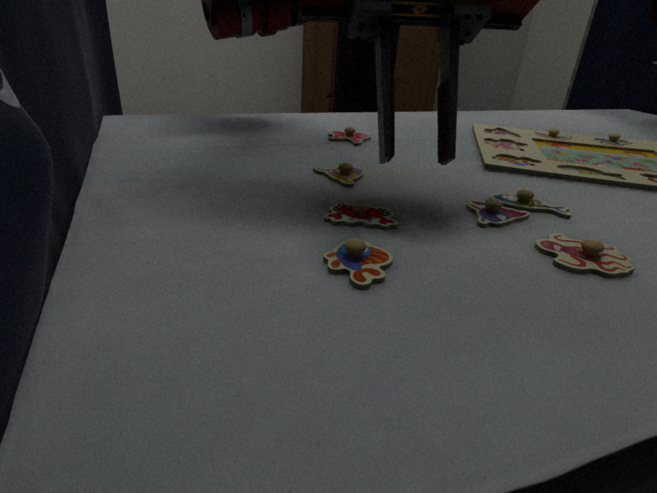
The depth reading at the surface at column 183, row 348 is 19.6 cm.
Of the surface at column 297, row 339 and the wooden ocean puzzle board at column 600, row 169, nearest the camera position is the surface at column 297, row 339.
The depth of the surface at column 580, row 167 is 48.2 cm.
